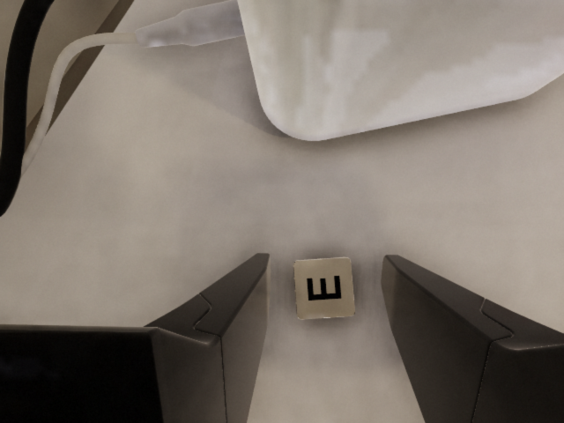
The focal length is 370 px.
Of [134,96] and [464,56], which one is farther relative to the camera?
[134,96]

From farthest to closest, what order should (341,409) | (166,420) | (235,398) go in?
(341,409) → (235,398) → (166,420)

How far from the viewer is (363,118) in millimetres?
108

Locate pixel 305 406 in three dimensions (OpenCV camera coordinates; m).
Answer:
(0.008, 0.065, 0.122)

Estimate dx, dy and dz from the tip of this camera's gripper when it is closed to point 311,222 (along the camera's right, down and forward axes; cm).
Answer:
(-0.3, -1.4, 1.7)

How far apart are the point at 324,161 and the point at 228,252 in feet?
0.153

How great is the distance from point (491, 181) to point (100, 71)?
147mm

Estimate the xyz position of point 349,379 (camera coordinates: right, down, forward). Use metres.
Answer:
(0.022, 0.056, 0.123)

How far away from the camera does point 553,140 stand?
0.130 m

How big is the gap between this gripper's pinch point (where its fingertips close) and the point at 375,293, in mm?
25

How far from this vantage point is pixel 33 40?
12.6cm

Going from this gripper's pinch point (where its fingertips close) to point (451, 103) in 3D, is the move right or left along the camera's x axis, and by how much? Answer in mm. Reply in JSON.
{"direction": "right", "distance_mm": 38}

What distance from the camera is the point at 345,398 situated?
122 millimetres

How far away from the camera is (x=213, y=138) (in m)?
0.134

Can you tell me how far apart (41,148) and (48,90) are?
23 mm

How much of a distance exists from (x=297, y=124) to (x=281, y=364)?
7.9 centimetres

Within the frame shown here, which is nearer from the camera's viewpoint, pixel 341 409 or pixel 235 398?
pixel 235 398

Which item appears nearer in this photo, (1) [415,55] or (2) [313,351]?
(1) [415,55]

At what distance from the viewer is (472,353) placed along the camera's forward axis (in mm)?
63

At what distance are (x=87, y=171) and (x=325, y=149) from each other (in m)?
0.086

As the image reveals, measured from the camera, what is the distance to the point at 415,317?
85mm

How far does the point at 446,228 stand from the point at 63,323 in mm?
137

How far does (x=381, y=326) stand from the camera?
0.125 meters

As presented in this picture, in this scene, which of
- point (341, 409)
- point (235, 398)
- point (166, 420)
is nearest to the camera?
point (166, 420)

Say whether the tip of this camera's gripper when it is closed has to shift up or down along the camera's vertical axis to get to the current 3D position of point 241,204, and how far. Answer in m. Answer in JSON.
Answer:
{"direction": "up", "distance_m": 0.020}

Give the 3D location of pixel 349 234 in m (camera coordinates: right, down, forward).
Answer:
(0.023, 0.008, 0.128)

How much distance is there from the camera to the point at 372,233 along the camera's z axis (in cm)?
12.8
